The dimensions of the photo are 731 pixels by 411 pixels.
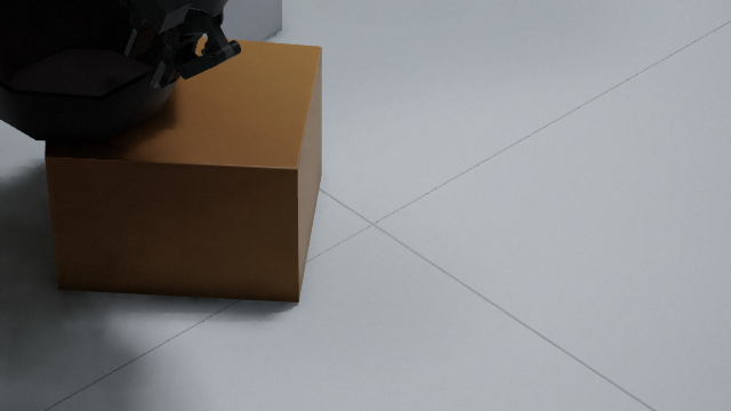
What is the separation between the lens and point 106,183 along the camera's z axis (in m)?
1.758

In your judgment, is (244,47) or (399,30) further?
(399,30)

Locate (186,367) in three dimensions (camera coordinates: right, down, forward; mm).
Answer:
(-154, 139, 1759)

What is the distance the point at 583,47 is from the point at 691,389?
534 mm

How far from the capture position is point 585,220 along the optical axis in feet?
6.324

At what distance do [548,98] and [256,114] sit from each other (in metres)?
0.407

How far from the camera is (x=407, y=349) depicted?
1.780 metres

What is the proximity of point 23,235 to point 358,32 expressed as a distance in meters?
0.470

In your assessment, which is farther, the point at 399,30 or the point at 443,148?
the point at 399,30

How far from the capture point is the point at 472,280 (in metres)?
1.856

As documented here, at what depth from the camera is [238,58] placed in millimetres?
1867

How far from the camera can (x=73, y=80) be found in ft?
5.987

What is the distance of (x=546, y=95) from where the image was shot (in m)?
2.093

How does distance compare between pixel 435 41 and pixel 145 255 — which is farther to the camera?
pixel 435 41

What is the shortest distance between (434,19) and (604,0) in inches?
7.57

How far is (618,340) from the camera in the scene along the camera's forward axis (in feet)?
5.881

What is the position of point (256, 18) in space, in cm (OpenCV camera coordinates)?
(-11.4, -19.5, 214.0)

